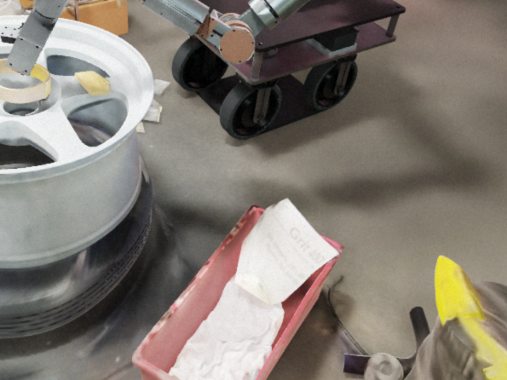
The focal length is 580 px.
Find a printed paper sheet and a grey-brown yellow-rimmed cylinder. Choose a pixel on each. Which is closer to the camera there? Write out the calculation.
Printed paper sheet: pixel (281, 229), depth ~ 118.1 cm
Grey-brown yellow-rimmed cylinder: pixel (474, 379), depth ~ 78.9 cm
Depths: 78.9 < 118.1
Answer: grey-brown yellow-rimmed cylinder
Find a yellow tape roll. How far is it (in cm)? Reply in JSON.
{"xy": [36, 95], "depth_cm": 105.2}
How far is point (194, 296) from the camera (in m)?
1.074
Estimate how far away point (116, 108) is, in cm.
129.1
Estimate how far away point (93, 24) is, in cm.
191.3
